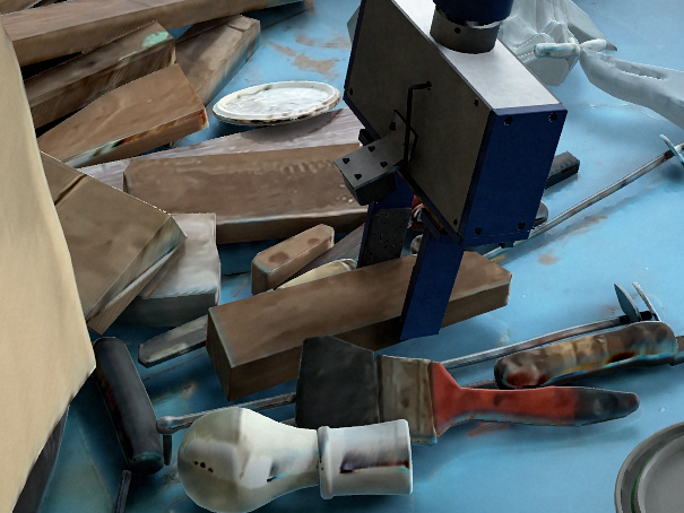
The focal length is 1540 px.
the red handled wide paintbrush at (353, 385) distance to camera = 85.8 cm
depth to the spot at (405, 60) = 84.2 cm
farther one between the spot at (243, 102) and the white light bulb at (232, 471) = the spot at (243, 102)
